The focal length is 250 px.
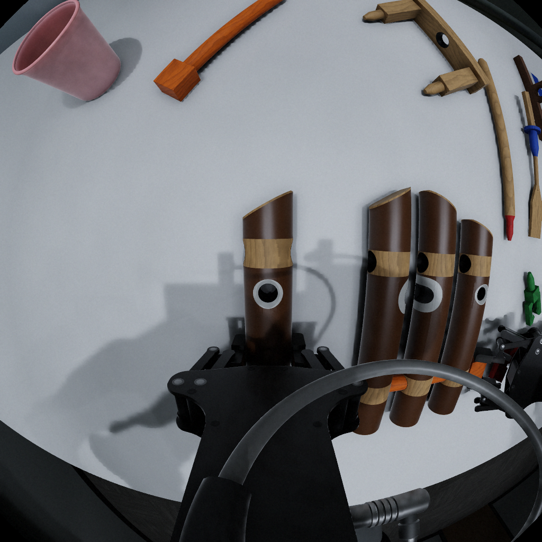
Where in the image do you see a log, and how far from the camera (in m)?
(471, 312), 0.153 m

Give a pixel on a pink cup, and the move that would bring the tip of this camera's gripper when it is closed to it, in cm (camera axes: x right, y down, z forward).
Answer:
[79, 62], offset (-13.7, -20.3, -7.2)

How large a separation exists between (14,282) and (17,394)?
0.204 metres

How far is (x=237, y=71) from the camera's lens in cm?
14.9

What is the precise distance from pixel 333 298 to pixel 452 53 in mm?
262

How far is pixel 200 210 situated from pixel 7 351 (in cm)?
34.9

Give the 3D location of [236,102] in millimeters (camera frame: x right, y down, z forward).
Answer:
(-25, -123, 154)

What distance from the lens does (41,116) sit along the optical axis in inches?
5.81

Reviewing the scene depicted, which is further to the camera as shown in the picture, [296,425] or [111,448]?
[111,448]

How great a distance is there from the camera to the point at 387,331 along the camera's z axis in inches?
5.99

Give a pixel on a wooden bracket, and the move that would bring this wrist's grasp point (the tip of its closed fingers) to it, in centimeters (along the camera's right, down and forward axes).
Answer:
[464,69], offset (17.5, -23.1, -4.6)

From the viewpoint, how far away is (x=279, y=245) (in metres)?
0.135

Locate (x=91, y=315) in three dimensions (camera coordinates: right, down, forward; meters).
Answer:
(-0.160, 0.040, 0.181)

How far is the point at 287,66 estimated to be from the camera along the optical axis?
0.148 metres

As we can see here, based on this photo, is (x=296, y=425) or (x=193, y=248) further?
(x=193, y=248)

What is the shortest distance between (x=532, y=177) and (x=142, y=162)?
39.2cm

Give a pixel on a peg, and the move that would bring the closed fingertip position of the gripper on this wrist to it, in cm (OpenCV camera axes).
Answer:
(169, 80), offset (-7.1, -18.7, -3.7)

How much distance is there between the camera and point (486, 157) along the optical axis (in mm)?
156

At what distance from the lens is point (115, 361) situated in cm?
18.8

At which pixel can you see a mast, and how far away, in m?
(489, 90), 0.134 m

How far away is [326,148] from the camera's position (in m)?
0.160

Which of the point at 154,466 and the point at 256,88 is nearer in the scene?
the point at 256,88
